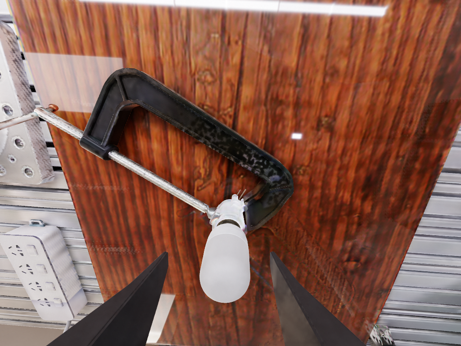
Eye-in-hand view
how far do my fingers have to go to hit the white power strip located at <37, 261>, each way
Give it in mm. Positive means right and down and forward.
[-339, 103, 141]
Which is nearer the fingertip pads, the bulb holder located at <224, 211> or the white light bulb located at <228, 239>?
white light bulb
Camera distance of pixel <294, 38> (mm)?
172
Which way is pixel <352, 61> from the fingertips, left or right, and how far (mm)? Count right as positive.
166
What distance along the pointing axis separates the jaws from pixel <352, 61> (mm)?
87
